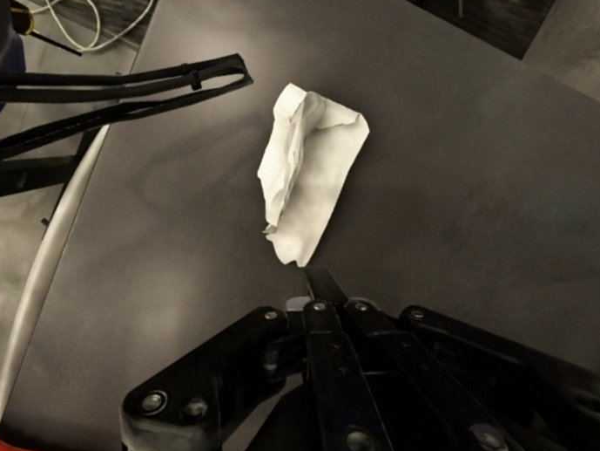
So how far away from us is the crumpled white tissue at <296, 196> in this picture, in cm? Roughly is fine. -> Its depth is about 23 centimetres.
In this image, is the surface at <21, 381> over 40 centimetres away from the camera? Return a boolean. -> false
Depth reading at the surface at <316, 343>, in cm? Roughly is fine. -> The surface at <316, 343> sits about 9 centimetres away.
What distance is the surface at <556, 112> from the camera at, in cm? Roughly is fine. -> I'd say 26 centimetres.
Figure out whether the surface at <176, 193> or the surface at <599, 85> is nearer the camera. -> The surface at <176, 193> is in front.
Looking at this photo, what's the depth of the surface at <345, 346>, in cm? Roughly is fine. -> Close to 9 centimetres.
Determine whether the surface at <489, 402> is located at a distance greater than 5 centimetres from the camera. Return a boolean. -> true
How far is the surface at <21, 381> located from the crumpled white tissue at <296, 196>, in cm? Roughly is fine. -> 29 centimetres
